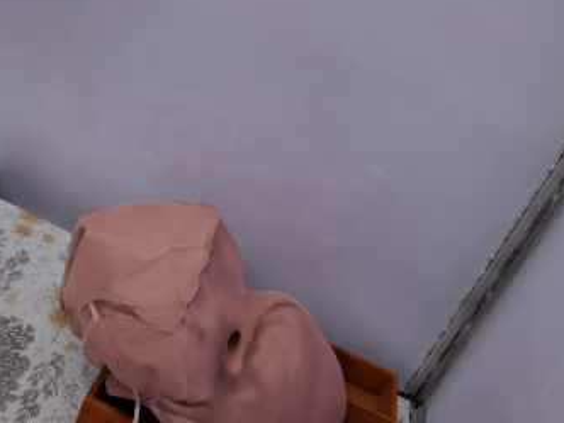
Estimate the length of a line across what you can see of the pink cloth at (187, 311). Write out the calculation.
Physical span ≈ 26.2 cm
Opposite edges: (63, 311), (307, 311)
Span in pixels = 307 - 63 = 244 px
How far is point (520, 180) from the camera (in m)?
0.851
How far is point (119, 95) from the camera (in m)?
0.960
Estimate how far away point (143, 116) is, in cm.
96.2
